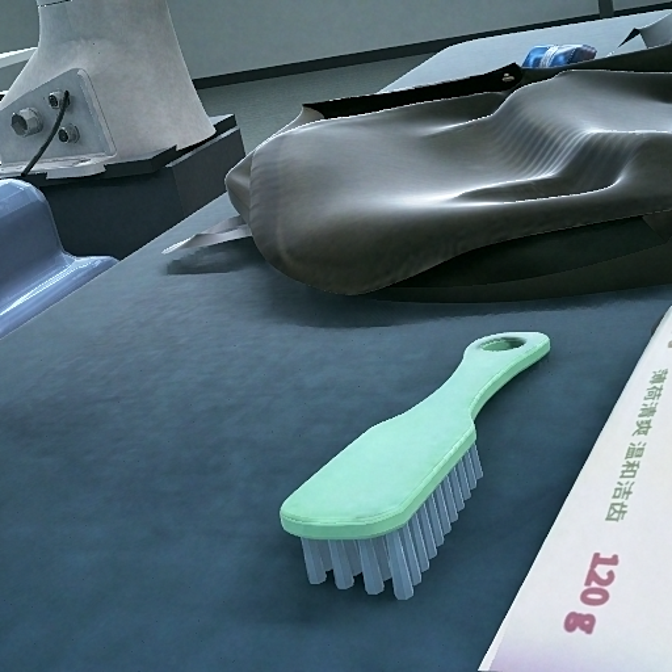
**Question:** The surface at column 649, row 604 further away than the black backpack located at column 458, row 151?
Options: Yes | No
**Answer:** No

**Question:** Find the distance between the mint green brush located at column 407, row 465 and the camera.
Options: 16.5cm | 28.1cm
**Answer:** 28.1cm

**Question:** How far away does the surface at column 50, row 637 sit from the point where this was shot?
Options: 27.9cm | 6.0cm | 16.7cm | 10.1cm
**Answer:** 27.9cm

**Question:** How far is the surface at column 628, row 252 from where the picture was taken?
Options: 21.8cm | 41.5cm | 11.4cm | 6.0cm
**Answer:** 41.5cm

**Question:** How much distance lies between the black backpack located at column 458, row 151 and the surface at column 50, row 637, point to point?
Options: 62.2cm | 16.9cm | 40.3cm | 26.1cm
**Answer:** 40.3cm

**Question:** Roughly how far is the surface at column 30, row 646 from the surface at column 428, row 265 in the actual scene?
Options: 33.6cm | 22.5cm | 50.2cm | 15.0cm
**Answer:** 22.5cm

